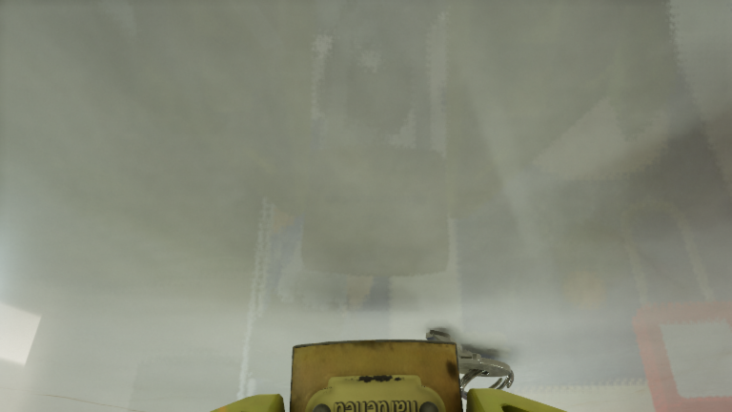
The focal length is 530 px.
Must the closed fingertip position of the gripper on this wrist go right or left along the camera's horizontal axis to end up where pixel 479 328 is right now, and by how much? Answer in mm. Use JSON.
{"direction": "right", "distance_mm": 23}

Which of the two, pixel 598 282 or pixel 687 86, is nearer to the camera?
pixel 687 86

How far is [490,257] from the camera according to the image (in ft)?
0.28

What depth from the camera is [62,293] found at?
0.10 m

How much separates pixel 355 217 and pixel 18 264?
0.06 metres

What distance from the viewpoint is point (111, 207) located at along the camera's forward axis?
0.237 feet

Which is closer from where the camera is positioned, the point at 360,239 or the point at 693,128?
the point at 693,128

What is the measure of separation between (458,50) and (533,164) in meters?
0.02

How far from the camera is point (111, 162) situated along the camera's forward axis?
0.06m

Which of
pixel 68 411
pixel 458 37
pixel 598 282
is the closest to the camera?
pixel 458 37

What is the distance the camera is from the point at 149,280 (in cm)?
9.4

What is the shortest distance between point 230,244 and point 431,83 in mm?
45

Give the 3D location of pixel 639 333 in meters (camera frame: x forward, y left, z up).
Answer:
(0.118, -0.061, -0.029)

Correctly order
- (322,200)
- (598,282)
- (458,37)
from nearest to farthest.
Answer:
(458,37)
(322,200)
(598,282)

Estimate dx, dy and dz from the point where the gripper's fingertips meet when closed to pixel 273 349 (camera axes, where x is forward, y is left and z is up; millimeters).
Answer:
(37, 25, 0)

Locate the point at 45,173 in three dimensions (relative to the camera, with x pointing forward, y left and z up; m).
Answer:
(0.065, 0.040, 0.004)

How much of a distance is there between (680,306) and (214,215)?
9.0cm

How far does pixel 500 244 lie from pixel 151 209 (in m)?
0.05

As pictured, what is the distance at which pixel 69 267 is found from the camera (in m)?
0.09

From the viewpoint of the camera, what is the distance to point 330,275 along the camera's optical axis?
3.60 inches

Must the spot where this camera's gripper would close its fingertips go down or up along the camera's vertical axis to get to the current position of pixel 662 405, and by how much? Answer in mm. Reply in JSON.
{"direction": "down", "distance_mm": 36}

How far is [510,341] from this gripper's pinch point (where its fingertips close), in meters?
0.04

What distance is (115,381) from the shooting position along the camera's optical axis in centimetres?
16.4

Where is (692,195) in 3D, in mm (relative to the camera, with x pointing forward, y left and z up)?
(68, -42, 1)

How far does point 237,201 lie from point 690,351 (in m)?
0.12

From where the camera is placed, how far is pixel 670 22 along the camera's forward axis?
1.75 inches

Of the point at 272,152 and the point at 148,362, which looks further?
the point at 148,362
